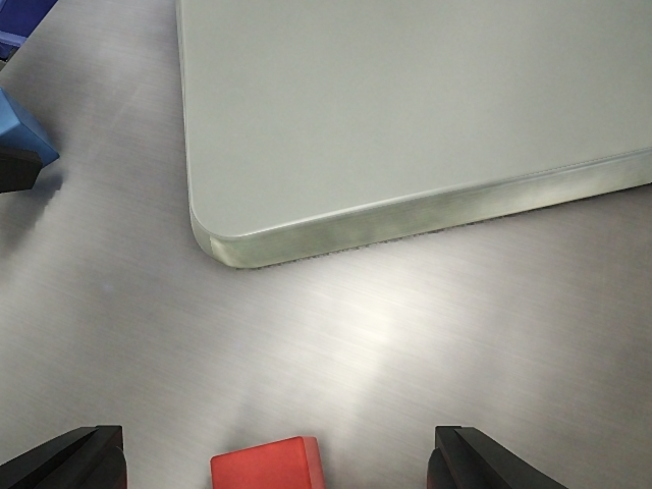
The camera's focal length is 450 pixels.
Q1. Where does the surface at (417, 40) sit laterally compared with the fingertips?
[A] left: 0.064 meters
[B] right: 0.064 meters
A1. [B] right: 0.064 meters

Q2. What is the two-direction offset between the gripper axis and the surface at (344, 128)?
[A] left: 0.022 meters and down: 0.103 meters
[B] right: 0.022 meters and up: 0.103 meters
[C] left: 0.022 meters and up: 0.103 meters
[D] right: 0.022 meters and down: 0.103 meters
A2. [B] right: 0.022 meters and up: 0.103 meters

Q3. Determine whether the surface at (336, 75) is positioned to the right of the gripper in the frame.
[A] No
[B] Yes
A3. [B] Yes

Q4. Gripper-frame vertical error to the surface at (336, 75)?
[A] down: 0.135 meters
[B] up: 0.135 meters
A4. [B] up: 0.135 meters

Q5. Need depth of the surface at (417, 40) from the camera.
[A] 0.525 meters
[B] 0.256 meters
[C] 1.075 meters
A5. [B] 0.256 meters

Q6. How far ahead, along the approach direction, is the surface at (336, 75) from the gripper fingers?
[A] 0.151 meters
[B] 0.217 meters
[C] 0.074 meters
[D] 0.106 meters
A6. [A] 0.151 meters

